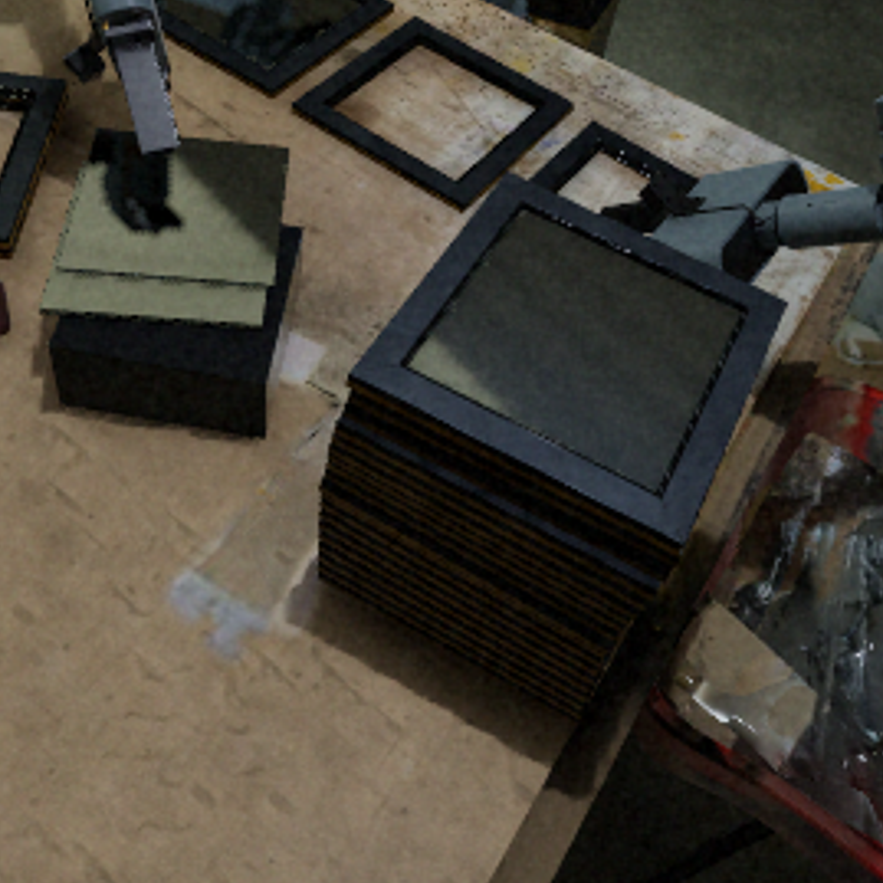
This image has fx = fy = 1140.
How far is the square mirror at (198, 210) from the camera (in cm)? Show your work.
Physical span ≈ 16.1 cm
Endpoints: (75, 198), (281, 219)
Span in pixels = √((281 - 75)² + (219 - 198)²) = 207 px
Depth = focal length × physical span / span in pixels = 1140 × 16.1 / 207 = 88.7 cm
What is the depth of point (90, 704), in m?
0.733
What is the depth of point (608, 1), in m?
2.308
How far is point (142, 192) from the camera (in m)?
0.918
